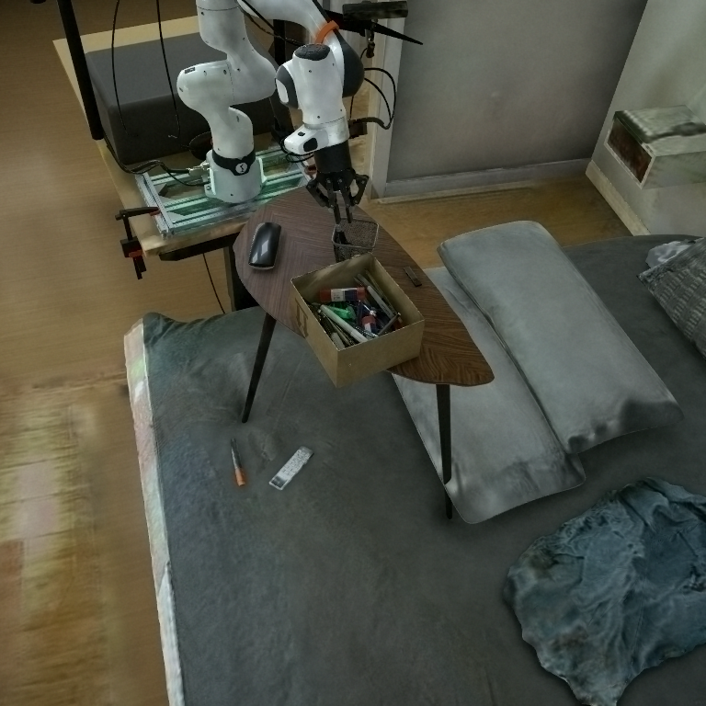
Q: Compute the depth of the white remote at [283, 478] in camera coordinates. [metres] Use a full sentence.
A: The distance between the lens and the white remote at [283, 478] is 1.87 m.
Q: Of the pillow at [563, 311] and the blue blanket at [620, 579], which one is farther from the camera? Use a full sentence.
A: Of the blue blanket at [620, 579] and the pillow at [563, 311], the more remote from the camera is the pillow.
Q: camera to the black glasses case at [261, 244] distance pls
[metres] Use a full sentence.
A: From the viewpoint of this photo, the black glasses case at [261, 244] is 1.72 m away.
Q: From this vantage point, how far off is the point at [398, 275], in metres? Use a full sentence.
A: The camera is separated from the point at [398, 275] by 1.71 m.
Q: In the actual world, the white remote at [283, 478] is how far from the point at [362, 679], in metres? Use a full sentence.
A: The vector from the white remote at [283, 478] to the point at [362, 679] has a length of 0.53 m.
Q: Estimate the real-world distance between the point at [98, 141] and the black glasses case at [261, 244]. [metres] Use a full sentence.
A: The estimated distance from the black glasses case at [261, 244] to the point at [98, 141] is 0.95 m.
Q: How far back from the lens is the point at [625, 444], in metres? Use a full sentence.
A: From the viewpoint of this photo, the point at [625, 444] is 1.98 m away.
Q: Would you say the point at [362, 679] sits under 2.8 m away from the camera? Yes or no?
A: yes
